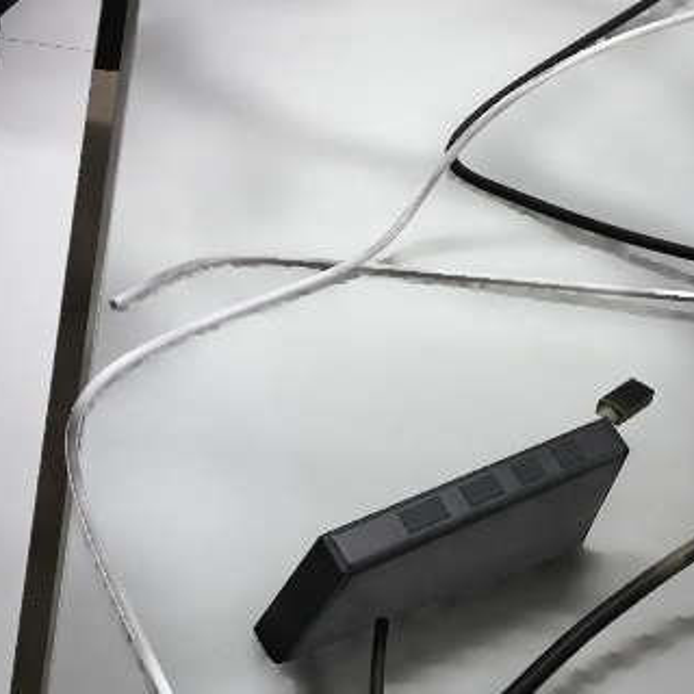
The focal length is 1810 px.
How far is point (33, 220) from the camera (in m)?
0.605
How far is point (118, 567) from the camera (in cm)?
47.9
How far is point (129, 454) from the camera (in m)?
0.517
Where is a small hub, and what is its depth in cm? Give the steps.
Location: (571, 480)
Edges: (260, 619), (622, 468)
Size in the image = √((622 − 260)² + (619 − 468)²) = 392 px
Actual size ≈ 10.8 cm
Distance = focal length × actual size ÷ size in the image = 1810 × 10.8 ÷ 392 = 49.9 cm
